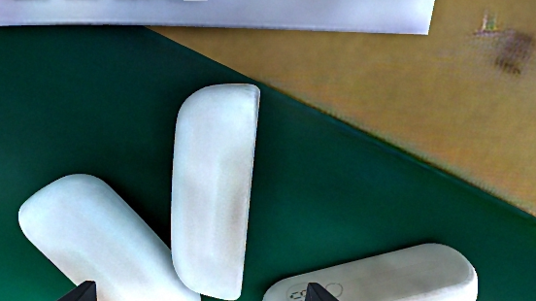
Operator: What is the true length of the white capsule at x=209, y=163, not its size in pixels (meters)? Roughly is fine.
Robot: 0.10 m
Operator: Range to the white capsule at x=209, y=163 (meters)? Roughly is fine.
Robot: 0.16 m
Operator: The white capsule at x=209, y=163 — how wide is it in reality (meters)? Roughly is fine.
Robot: 0.04 m
